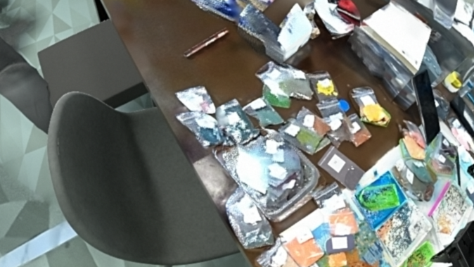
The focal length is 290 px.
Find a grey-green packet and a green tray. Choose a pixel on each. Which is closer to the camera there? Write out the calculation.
Grey-green packet: pixel (301, 86), depth: about 59.5 cm
Green tray: pixel (424, 255), depth: about 40.6 cm
Compare the depths: 40.6 < 59.5
Answer: green tray
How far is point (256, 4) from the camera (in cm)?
73.3
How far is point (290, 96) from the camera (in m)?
0.584
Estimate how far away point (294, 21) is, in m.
0.641
